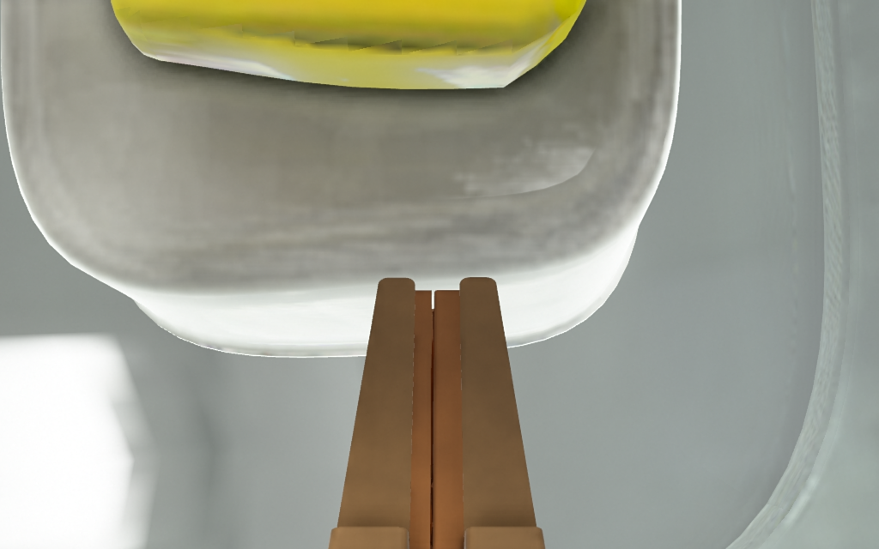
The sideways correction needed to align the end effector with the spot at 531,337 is one inch right.
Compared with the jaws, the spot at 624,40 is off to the right.
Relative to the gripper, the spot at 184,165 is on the left.
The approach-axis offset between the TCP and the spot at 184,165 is two inches.
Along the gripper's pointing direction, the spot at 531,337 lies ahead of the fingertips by three inches.
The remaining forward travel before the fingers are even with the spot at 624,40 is three inches.
